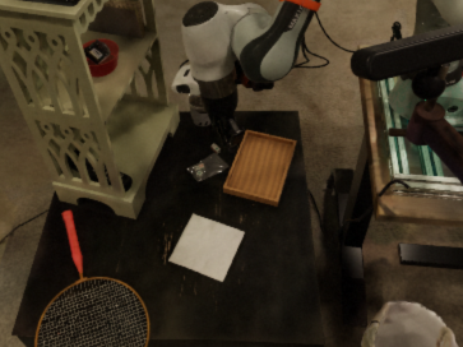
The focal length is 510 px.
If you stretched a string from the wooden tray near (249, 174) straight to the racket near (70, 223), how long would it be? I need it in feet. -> 1.8 feet.
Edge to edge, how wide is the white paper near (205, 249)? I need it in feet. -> 0.5 feet.
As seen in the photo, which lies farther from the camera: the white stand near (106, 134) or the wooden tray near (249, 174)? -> The wooden tray.
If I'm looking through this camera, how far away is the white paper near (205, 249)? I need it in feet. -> 4.7 feet.
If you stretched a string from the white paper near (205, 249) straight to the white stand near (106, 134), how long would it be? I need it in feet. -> 1.5 feet.
